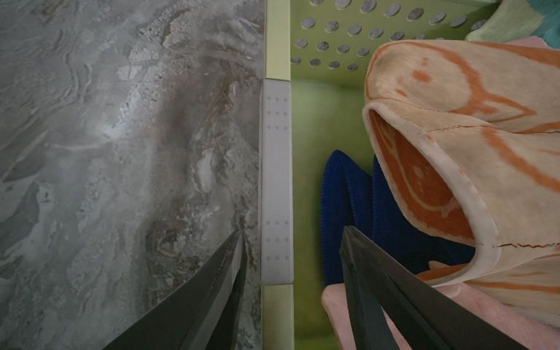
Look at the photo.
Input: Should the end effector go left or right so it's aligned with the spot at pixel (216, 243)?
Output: Left.
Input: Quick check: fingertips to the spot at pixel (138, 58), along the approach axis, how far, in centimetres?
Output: 12.1 centimetres.
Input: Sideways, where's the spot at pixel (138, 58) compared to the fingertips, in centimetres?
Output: 11.0 centimetres to the left.
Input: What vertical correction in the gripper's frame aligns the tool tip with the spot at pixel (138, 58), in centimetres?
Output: 6.0 centimetres up.
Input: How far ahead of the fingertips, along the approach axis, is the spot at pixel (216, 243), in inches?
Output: 1.7 inches.
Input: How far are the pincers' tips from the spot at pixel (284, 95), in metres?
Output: 0.059 metres.
